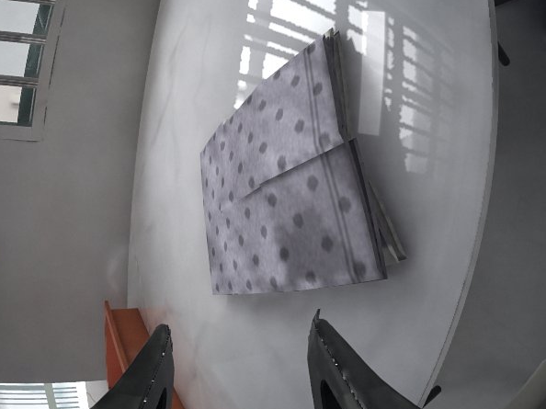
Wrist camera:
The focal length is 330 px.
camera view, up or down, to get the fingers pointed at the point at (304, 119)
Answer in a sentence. For pointing at the point at (304, 119), the required shift in the wrist image is up.
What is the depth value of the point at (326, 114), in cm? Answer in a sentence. In this image, the depth of the point at (326, 114) is roughly 18.1 cm.
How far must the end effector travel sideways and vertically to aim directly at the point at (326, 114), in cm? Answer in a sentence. To line the gripper up with the point at (326, 114), it should move 5.2 cm right and 4.2 cm up.
